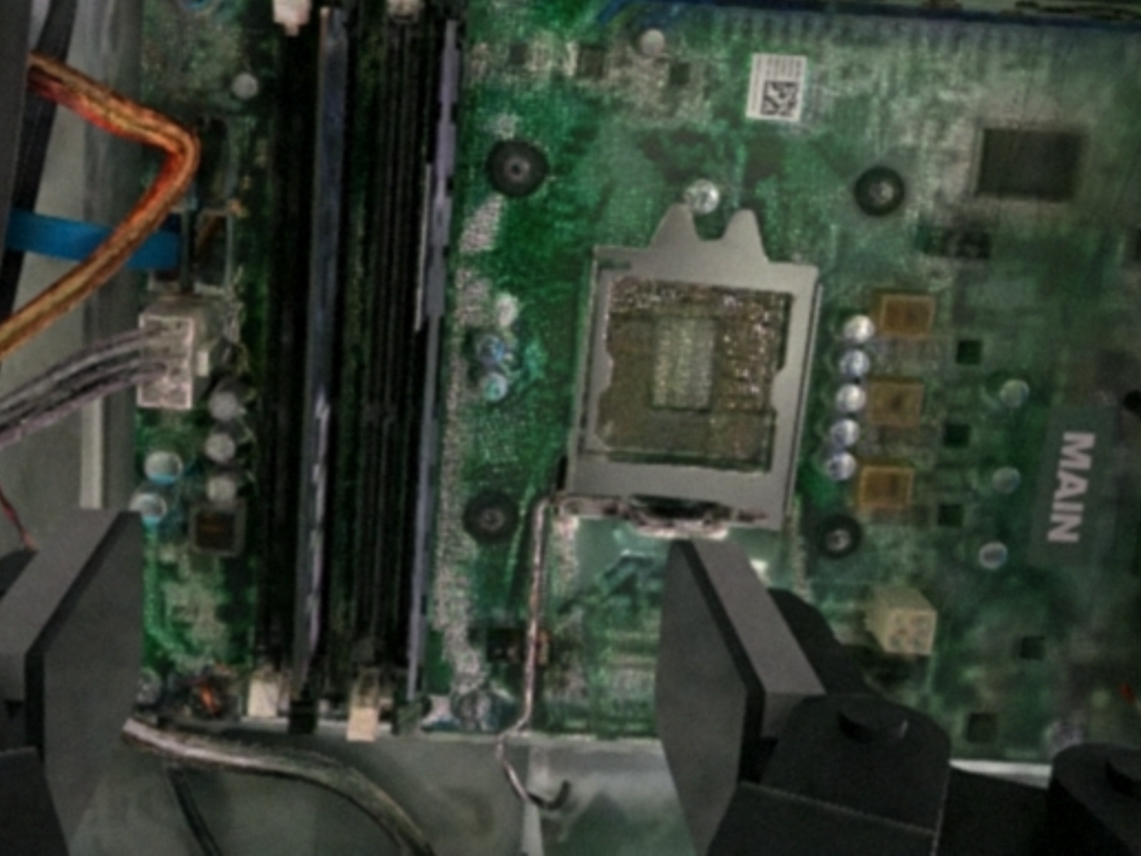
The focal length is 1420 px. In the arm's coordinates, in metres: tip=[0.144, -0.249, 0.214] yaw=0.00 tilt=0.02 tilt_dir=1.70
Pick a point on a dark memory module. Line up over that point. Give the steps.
Dark memory module: at (445, 144)
Going straight down, the gripper lands at: (422, 330)
Error right in the picture ≈ 0.002 m
Error up in the picture ≈ 0.040 m
Picture right, in the arm's axes = (cos(yaw), sin(yaw)) = (cos(0.00), sin(0.00)) = (1.000, 0.000)
Picture up, in the arm's axes = (-sin(yaw), cos(yaw)) = (0.000, 1.000)
Move = error right × picture right + error up × picture up = 0.002 × (1.000, 0.000) + 0.040 × (0.000, 1.000) = (0.002, 0.040) m
Target = tip + move = (0.144, -0.249) + (0.002, 0.040) = (0.146, -0.209) m
Length of the move = √(0.002² + 0.040²) = 0.040 m
Lined up before the move (within 0.02 m)? 0.040 ≥ 0.02, so no
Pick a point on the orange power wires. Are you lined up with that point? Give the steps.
Orange power wires: at (175, 180)
Going straight down, the gripper lands at: (422, 330)
Error right in the picture ≈ -0.047 m
Error up in the picture ≈ 0.030 m
Picture right, in the arm's axes = (cos(yaw), sin(yaw)) = (cos(0.00), sin(0.00)) = (1.000, 0.000)
Picture up, in the arm's axes = (-sin(yaw), cos(yaw)) = (0.000, 1.000)
Move = error right × picture right + error up × picture up = -0.047 × (1.000, 0.000) + 0.030 × (0.000, 1.000) = (-0.047, 0.030) m
Target = tip + move = (0.144, -0.249) + (-0.047, 0.030) = (0.097, -0.219) m
Length of the move = √((-0.047)² + 0.030²) = 0.056 m
Lined up (within 0.02 m)? 0.056 ≥ 0.02, so no
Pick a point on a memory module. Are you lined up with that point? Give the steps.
Memory module: at (330, 169)
Going straight down, the gripper lands at: (422, 330)
Error right in the picture ≈ -0.019 m
Error up in the picture ≈ 0.033 m
Picture right, in the arm's axes = (cos(yaw), sin(yaw)) = (cos(0.00), sin(0.00)) = (1.000, 0.000)
Picture up, in the arm's axes = (-sin(yaw), cos(yaw)) = (0.000, 1.000)
Move = error right × picture right + error up × picture up = -0.019 × (1.000, 0.000) + 0.033 × (0.000, 1.000) = (-0.019, 0.033) m
Target = tip + move = (0.144, -0.249) + (-0.019, 0.033) = (0.125, -0.216) m
Length of the move = √((-0.019)² + 0.033²) = 0.038 m
Lined up (within 0.02 m)? 0.038 ≥ 0.02, so no
